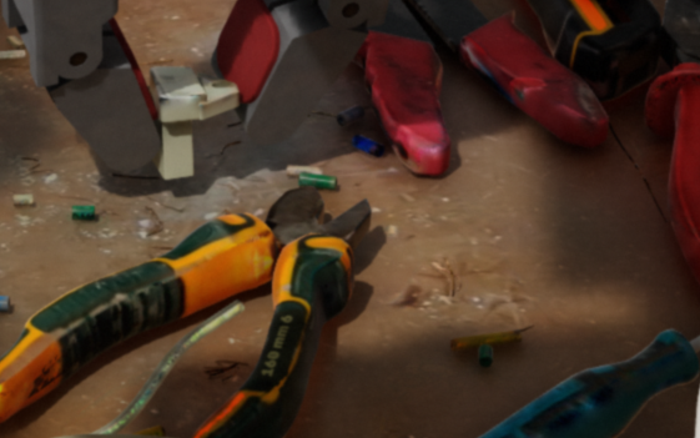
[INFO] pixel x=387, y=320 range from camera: 1180 mm
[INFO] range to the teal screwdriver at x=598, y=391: 1095 mm
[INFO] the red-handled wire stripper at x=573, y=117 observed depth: 1270 mm
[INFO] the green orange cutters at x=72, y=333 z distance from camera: 1134 mm
